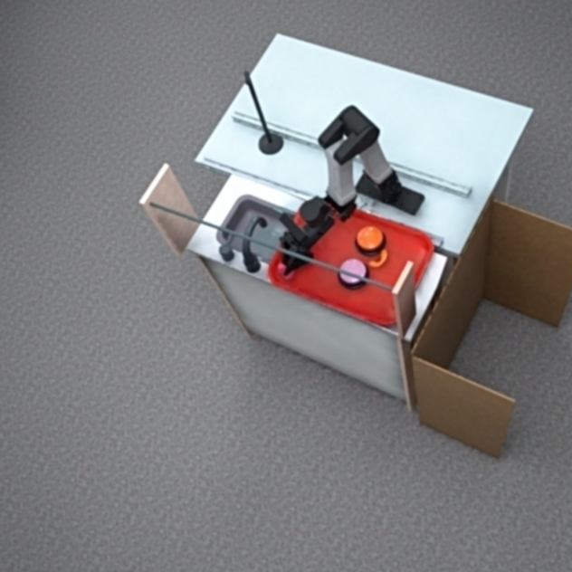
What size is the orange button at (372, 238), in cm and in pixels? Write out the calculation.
True size ≈ 8.4 cm
Edge pixels: (359, 252), (380, 230)
Size in pixels = √((380 − 359)² + (252 − 230)²) = 30 px
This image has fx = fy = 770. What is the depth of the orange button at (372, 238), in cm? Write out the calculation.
Distance = focal length × true size ÷ size in pixels = 770 × 8.4 ÷ 30 = 215.6 cm
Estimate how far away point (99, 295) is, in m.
3.064
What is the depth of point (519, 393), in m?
2.718
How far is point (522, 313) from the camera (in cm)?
282.0
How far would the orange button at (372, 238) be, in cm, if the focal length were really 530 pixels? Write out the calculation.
Distance = focal length × true size ÷ size in pixels = 530 × 8.4 ÷ 30 = 148.4 cm
